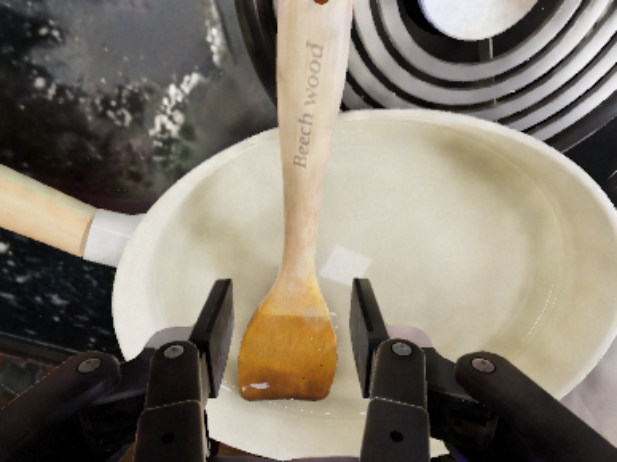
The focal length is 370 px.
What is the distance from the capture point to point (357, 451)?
30.8 centimetres

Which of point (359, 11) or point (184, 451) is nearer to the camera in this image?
point (184, 451)

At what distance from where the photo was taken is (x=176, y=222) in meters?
0.209

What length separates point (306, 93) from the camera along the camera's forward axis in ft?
0.392

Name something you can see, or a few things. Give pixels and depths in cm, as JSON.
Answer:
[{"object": "wooden utensil", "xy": [295, 289], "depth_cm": 20.9}]

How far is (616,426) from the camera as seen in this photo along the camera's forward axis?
0.243 meters

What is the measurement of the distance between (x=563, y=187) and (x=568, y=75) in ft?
0.187

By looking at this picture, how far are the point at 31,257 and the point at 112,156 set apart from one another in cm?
10.9

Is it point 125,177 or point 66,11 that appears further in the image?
point 125,177

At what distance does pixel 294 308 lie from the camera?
0.761 ft

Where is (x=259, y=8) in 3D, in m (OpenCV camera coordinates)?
(-0.024, -0.104, 0.174)

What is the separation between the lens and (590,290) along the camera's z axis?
0.717ft

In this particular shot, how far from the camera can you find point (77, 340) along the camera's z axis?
1.002ft

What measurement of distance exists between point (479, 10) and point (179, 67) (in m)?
0.146

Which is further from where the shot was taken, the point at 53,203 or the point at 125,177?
the point at 125,177

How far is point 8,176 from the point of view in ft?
0.566

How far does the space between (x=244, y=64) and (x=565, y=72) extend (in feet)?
0.524

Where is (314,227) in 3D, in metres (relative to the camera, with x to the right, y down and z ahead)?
(0.002, -0.002, 0.168)
